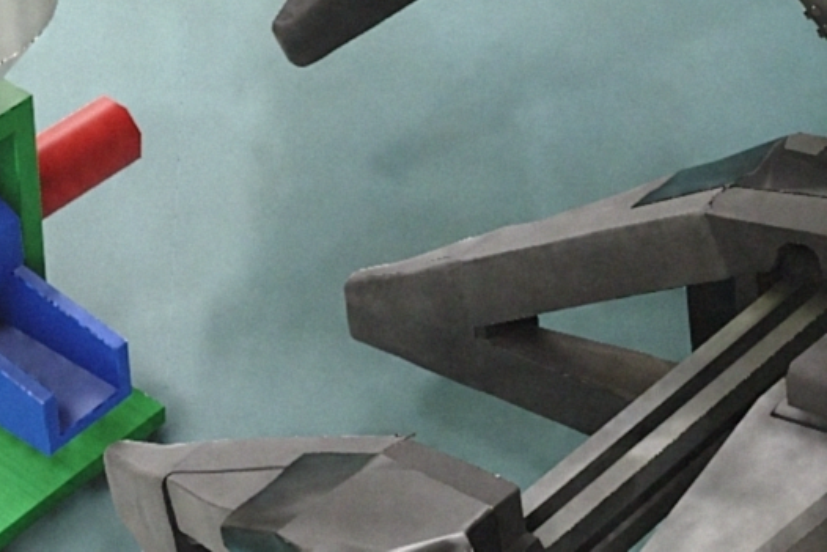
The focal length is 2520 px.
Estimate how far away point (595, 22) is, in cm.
54.6
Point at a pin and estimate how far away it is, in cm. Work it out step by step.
Position in the image: (68, 175)
Endpoints: (59, 122), (98, 185)
Size in pixels = √((98 − 59)² + (185 − 122)²) = 74 px
Physical size ≈ 1.3 cm
Depth = focal length × physical size ÷ size in pixels = 2520 × 1.3 ÷ 74 = 44.3 cm
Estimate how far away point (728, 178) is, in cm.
35.9
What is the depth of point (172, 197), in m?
0.498
